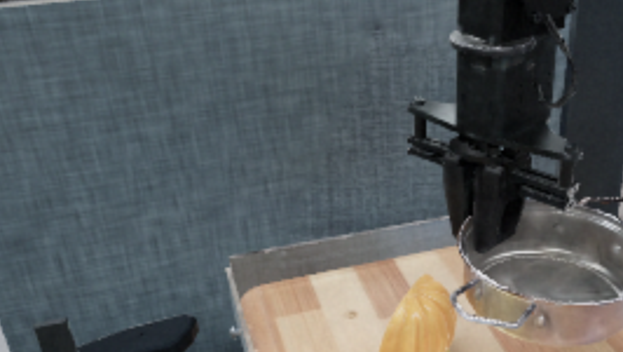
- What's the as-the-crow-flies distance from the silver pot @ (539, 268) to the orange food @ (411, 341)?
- About 7.9 centimetres apart.
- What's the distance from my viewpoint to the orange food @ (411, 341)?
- It's 40.4 centimetres away.
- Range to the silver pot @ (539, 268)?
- That's 41.1 centimetres.
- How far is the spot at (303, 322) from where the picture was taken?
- 49.5 centimetres.
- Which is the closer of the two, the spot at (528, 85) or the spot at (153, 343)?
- The spot at (528, 85).
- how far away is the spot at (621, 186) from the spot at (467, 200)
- The distance is about 15.6 centimetres.
